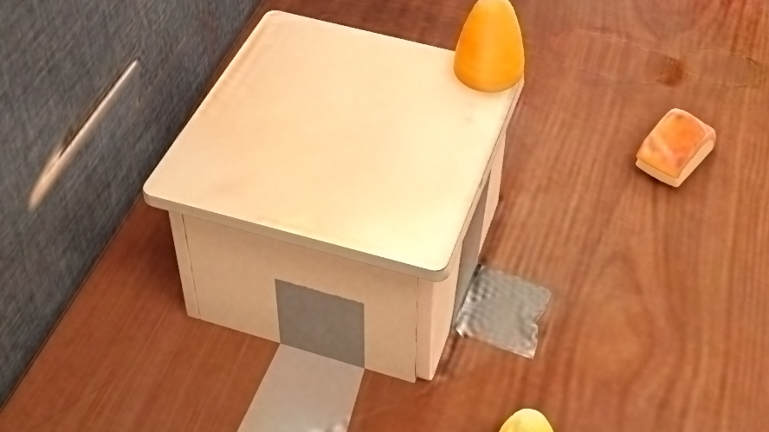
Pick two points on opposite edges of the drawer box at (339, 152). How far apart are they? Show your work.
Real span ≈ 19.9 cm
Endpoints: (292, 14), (416, 376)
Span in the image = √((416 - 292)² + (376 - 14)²) = 383 px
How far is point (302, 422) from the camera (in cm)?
53.7
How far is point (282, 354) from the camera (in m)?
0.565
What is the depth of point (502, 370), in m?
0.564
